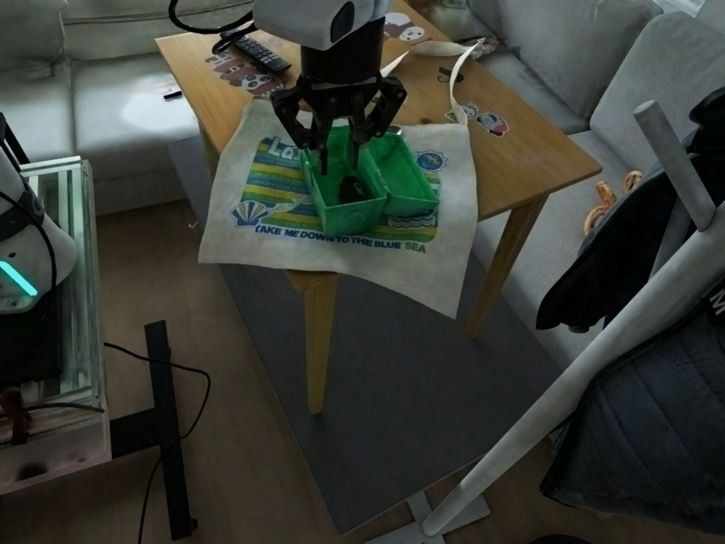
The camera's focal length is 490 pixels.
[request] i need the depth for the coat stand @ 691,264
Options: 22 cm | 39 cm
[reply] 39 cm
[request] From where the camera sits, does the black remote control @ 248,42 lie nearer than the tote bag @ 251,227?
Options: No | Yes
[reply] No
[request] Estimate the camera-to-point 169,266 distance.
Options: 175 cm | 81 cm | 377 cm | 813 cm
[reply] 175 cm
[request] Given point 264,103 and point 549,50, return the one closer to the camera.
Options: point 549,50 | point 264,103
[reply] point 264,103
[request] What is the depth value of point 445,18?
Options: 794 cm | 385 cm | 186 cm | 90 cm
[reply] 186 cm
